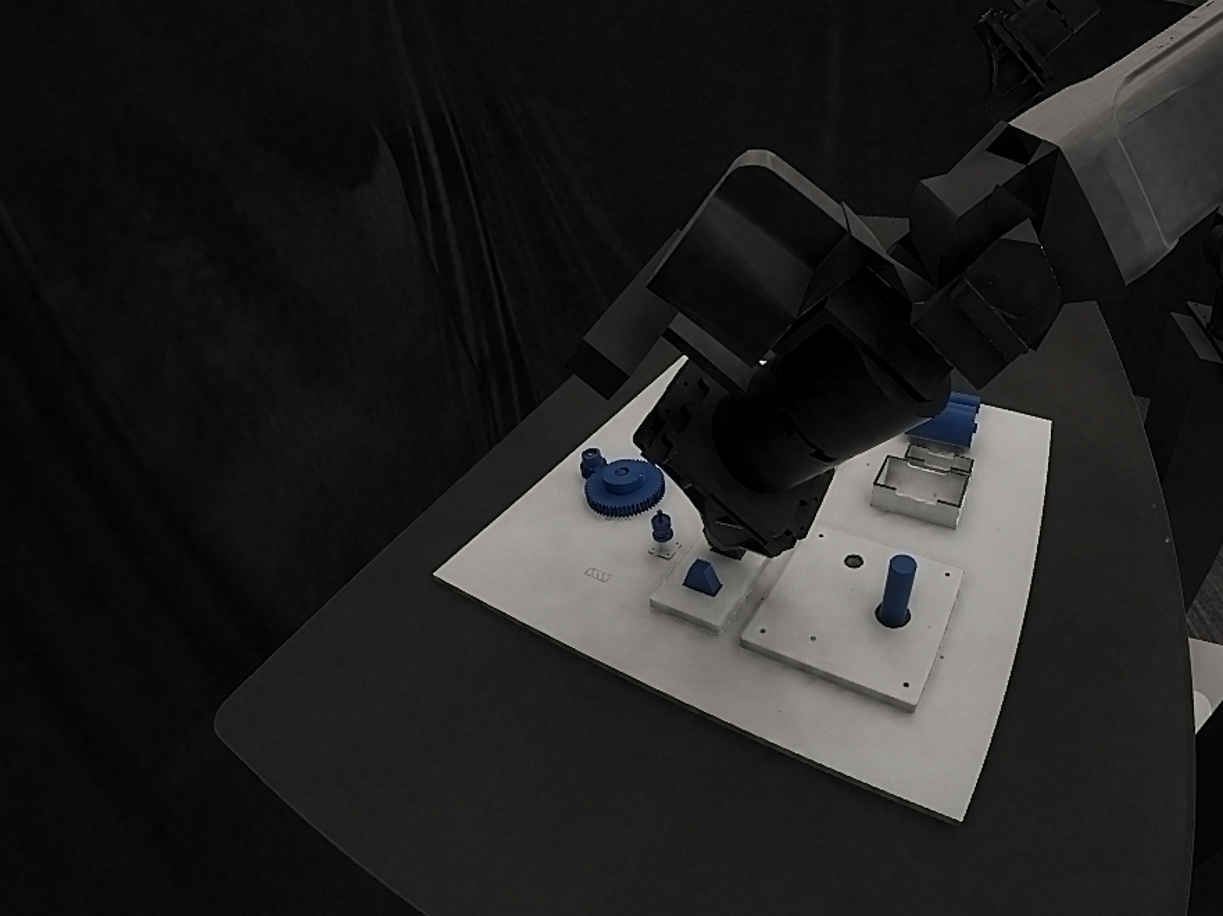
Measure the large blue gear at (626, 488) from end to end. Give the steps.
Actual size: about 6.3 cm
Edges: (584, 488), (664, 488)
Size in pixels = 664 - 584 = 80 px
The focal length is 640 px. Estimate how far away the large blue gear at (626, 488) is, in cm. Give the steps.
Distance = focal length * actual size / size in pixels = 640 * 6.3 / 80 = 50.4 cm
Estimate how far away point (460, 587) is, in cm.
45.3
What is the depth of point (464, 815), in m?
0.311
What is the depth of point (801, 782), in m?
0.276
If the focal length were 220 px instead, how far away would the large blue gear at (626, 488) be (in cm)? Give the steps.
Distance = focal length * actual size / size in pixels = 220 * 6.3 / 80 = 17.3 cm
